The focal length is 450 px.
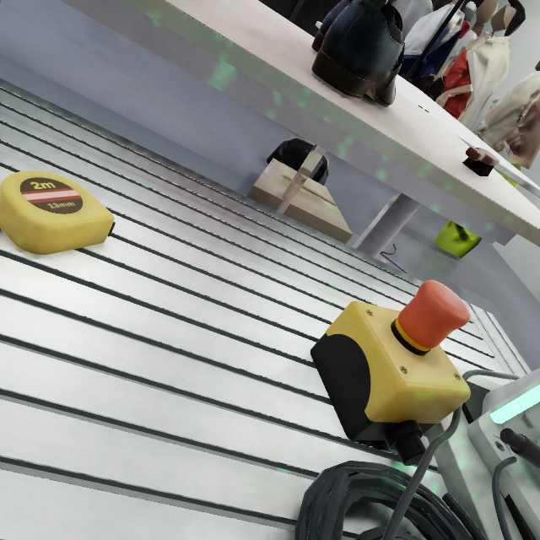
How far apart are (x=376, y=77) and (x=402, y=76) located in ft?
6.069

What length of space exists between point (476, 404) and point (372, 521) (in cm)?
16.7

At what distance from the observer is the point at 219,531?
21.0cm

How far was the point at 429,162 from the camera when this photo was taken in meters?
0.490

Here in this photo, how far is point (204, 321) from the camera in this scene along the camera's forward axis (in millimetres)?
314

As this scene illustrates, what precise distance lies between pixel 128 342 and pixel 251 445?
92mm

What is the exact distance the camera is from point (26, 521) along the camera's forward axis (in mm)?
174

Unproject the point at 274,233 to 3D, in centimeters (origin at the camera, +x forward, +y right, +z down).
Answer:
(47.5, 0.5, -3.9)

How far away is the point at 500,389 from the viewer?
0.386 m

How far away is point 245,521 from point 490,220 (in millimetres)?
537

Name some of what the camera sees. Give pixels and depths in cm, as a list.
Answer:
- black shoe (342, 57): 49.1 cm
- emergency stop button (384, 373): 28.4 cm
- tape measure (49, 223): 26.9 cm
- shoe brush (478, 155): 56.1 cm

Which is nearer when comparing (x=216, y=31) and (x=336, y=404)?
(x=336, y=404)

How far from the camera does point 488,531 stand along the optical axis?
0.279 metres

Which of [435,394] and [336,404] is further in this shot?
[336,404]

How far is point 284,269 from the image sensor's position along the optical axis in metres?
0.428

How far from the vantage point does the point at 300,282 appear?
1.397 ft

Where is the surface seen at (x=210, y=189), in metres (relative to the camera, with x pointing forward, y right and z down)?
(0.475, -0.063, -0.085)

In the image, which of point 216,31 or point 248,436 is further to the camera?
point 216,31
